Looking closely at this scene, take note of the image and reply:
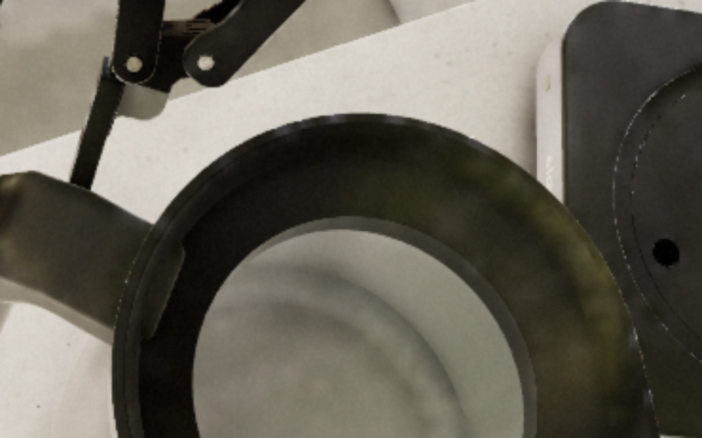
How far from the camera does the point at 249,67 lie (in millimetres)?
707

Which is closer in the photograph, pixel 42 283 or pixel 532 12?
pixel 42 283

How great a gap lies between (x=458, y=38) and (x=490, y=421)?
179mm

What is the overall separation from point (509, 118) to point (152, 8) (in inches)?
9.56

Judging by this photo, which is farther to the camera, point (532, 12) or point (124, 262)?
point (532, 12)

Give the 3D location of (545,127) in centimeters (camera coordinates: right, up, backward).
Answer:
(7.7, 3.6, -53.2)

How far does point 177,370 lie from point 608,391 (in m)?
0.110

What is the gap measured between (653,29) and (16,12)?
33.5cm

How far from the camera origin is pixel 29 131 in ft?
2.186

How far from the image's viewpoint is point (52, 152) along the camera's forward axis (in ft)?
1.637

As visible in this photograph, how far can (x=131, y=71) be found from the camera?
344mm

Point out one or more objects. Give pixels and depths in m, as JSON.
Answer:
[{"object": "steel jug", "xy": [255, 365], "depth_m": 0.483}]

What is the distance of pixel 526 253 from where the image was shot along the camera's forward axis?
1.167ft

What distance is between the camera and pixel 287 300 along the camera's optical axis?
19.37 inches

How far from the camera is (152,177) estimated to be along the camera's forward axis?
0.506 m

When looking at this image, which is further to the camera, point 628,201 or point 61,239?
point 628,201

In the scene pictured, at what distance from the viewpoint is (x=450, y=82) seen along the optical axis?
1.805 ft

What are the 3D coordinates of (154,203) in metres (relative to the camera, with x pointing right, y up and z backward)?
(-0.075, 0.006, -0.503)
